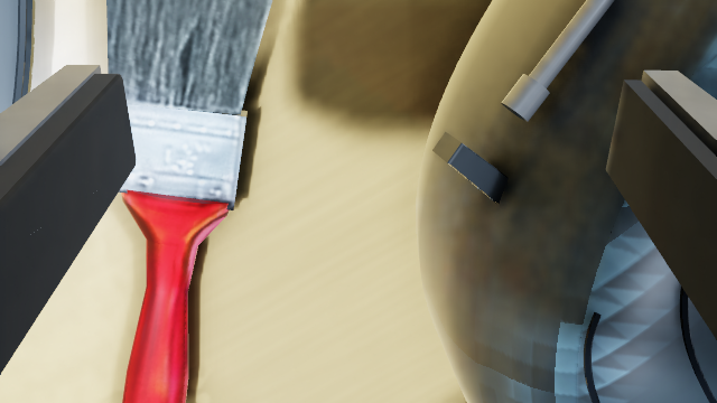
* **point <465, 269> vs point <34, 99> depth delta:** 7.1 cm
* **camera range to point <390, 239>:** 24.3 cm
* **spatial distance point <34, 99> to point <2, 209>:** 2.3 cm
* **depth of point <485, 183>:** 13.5 cm
